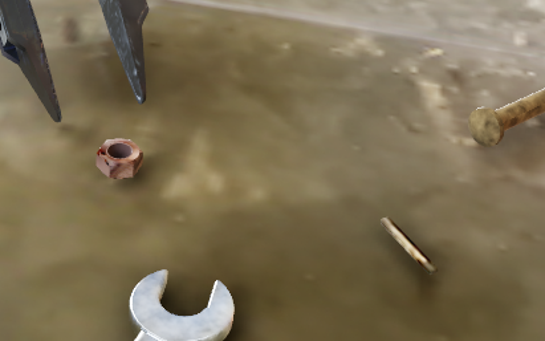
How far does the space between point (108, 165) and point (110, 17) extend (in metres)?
0.064

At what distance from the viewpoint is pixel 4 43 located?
0.437m

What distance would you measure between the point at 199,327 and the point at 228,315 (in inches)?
0.46

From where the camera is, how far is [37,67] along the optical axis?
430mm

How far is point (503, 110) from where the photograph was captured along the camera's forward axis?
481mm

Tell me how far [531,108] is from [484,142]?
1.12 inches

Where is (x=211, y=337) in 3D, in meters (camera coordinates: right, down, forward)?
(-0.020, 0.055, 0.372)

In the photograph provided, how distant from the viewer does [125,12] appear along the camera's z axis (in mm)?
447

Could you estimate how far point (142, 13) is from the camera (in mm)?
450

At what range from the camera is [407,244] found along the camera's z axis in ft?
1.393

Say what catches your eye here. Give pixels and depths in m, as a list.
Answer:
- small splinter [397,234]: 0.429 m
- rusty bolt [492,128]: 0.472 m

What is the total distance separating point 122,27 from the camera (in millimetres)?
449

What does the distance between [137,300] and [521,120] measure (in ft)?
0.643

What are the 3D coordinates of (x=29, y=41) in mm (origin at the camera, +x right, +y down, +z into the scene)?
(-93, -49, 430)

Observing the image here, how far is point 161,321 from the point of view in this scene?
0.375 meters

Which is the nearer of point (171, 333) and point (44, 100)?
point (171, 333)

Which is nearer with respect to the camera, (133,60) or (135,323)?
(135,323)

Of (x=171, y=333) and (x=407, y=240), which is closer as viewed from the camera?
(x=171, y=333)
